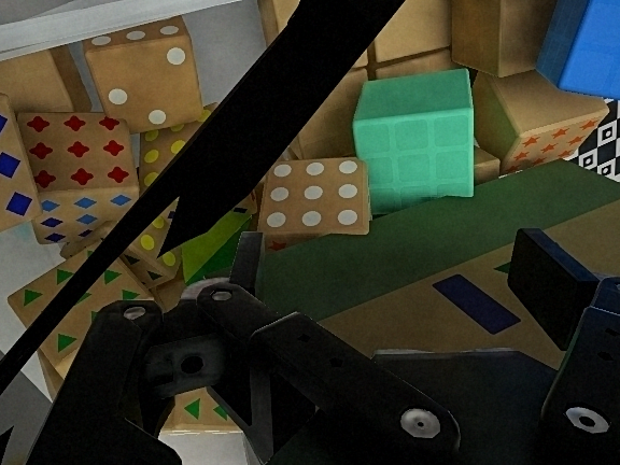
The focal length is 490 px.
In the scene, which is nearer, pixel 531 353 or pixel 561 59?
pixel 531 353

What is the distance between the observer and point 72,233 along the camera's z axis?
28.9cm

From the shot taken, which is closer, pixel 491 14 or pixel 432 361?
pixel 432 361

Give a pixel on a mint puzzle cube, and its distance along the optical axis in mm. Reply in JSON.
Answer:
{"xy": [409, 128], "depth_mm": 246}

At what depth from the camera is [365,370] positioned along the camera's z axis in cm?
8.4

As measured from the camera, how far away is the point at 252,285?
12.3 cm

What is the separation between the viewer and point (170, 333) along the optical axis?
111 millimetres

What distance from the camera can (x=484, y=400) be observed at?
86 millimetres

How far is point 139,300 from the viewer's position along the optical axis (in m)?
0.11

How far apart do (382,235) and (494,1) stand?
0.14 meters

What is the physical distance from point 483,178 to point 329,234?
12.8cm

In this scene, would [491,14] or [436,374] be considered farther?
[491,14]

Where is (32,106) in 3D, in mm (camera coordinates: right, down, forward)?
(-152, -69, 273)

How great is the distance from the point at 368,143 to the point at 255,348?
179mm

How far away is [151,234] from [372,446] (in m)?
0.26

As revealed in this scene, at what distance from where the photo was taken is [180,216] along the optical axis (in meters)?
0.02

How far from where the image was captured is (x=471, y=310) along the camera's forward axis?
0.19 meters

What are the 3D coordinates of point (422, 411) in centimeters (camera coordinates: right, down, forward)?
(1.7, 2.7, 7.5)
